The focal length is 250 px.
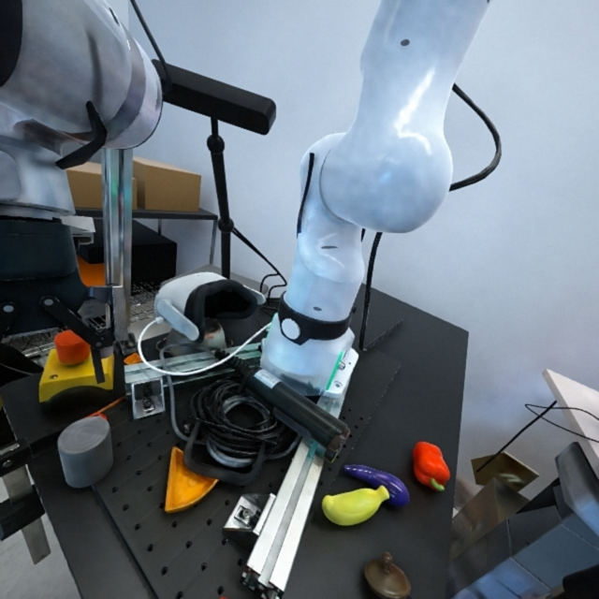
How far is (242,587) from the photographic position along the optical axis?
0.245 m

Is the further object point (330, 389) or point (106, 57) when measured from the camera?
point (330, 389)

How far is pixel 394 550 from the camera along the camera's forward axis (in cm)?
31.3

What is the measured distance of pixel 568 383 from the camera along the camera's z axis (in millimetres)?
600

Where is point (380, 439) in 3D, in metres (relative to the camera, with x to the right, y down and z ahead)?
(0.147, 0.253, 0.457)

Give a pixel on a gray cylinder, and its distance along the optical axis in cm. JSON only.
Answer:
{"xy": [94, 435], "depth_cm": 27.4}

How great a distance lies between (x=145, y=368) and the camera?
0.398 metres

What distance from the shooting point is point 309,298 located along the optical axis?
360 mm

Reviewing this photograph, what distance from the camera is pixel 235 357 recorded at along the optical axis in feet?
1.437

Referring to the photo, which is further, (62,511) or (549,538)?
(549,538)

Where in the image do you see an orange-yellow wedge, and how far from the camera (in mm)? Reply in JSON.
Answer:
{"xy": [194, 489], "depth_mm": 301}

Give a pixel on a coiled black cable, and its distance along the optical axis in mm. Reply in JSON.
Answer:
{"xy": [211, 414], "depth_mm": 358}

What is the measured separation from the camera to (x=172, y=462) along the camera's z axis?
0.312 metres

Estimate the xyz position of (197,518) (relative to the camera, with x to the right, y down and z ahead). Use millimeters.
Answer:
(-114, 245, 282)

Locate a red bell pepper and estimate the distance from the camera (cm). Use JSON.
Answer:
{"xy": [430, 473], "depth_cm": 38.2}

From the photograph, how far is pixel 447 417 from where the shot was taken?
0.554 m

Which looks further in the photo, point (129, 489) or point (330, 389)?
point (330, 389)

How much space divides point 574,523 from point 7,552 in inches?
51.57

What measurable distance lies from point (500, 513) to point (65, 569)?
1.233 meters

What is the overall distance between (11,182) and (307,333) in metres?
0.325

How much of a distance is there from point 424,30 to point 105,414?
1.924 feet

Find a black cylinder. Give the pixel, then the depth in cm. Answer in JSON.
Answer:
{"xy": [331, 429], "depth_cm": 33.6}
